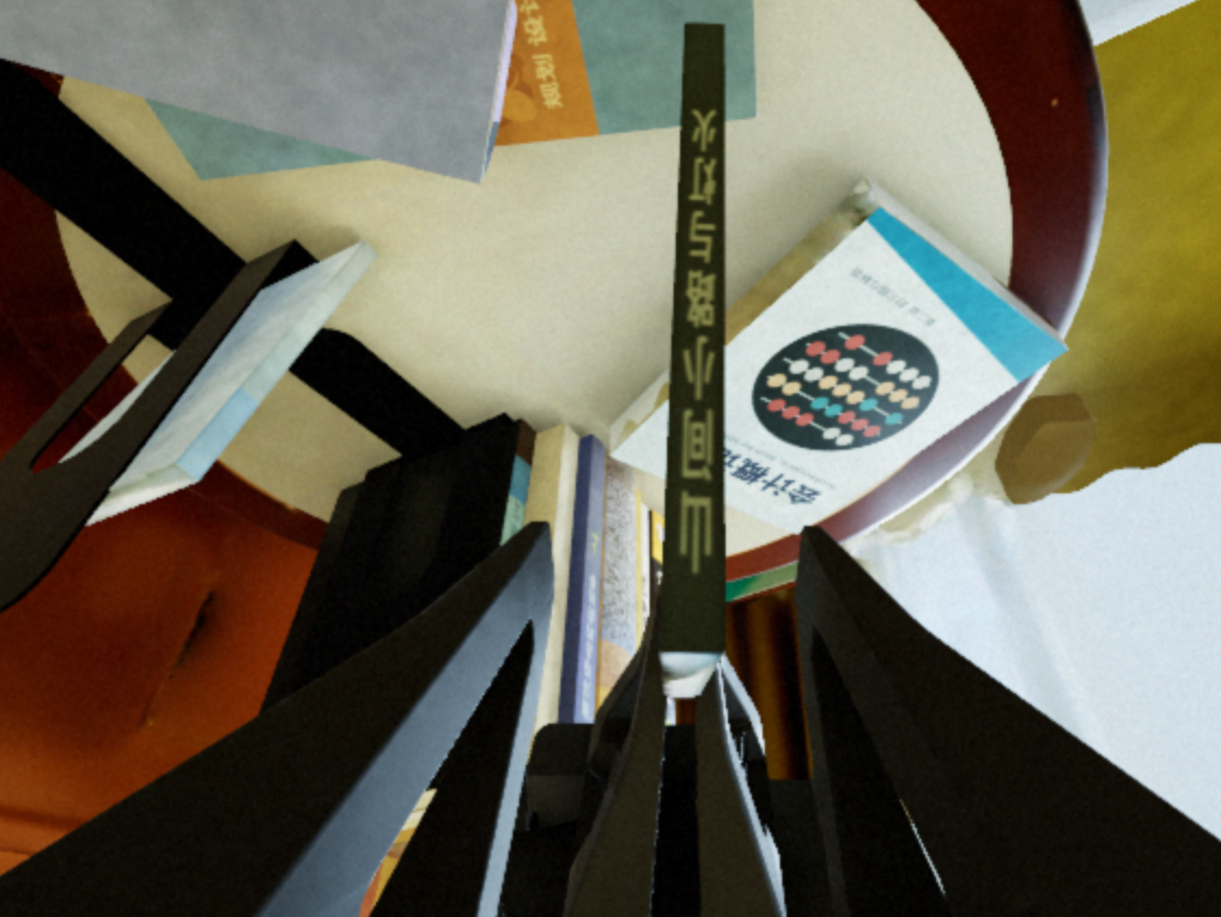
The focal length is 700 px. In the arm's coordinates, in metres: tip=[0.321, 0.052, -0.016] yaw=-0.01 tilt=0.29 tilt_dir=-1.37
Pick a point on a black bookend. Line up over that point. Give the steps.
Black bookend: at (340, 377)
Spot straight below the gripper: (670, 415)
Offset right in the picture ≈ -0.192 m
Offset up in the picture ≈ -0.204 m, after correcting for the viewing angle (in raw pixels, the point is above the landing spot)
Picture right, in the arm's axes = (cos(yaw), sin(yaw)) = (cos(-0.01), sin(-0.01)) = (1.000, -0.010)
Picture up, in the arm's axes = (-sin(yaw), cos(yaw)) = (0.010, 1.000)
Move = offset right · picture right + offset up · picture up = -0.192 · (1.000, -0.010) + (-0.204) · (0.010, 1.000) = (-0.194, -0.202) m
New position = tip + move = (0.321, 0.052) + (-0.194, -0.202) = (0.127, -0.150) m
Length of the move = √((-0.194)² + (-0.202)²) = 0.280 m
Lined up already (within 0.02 m)? 0.280 ≥ 0.02, so no
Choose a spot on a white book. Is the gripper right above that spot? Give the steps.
White book: at (831, 355)
Spot straight below the gripper: (670, 415)
Offset right in the picture ≈ 0.096 m
Offset up in the picture ≈ -0.172 m, after correcting for the viewing angle (in raw pixels, the point is above the landing spot)
Picture right, in the arm's axes = (cos(yaw), sin(yaw)) = (cos(-0.01), sin(-0.01)) = (1.000, -0.010)
Picture up, in the arm's axes = (-sin(yaw), cos(yaw)) = (0.010, 1.000)
Move = offset right · picture right + offset up · picture up = 0.096 · (1.000, -0.010) + (-0.172) · (0.010, 1.000) = (0.094, -0.173) m
New position = tip + move = (0.321, 0.052) + (0.094, -0.173) = (0.415, -0.121) m
Length of the move = √(0.094² + (-0.173)²) = 0.197 m
Lined up (within 0.02 m)? 0.197 ≥ 0.02, so no
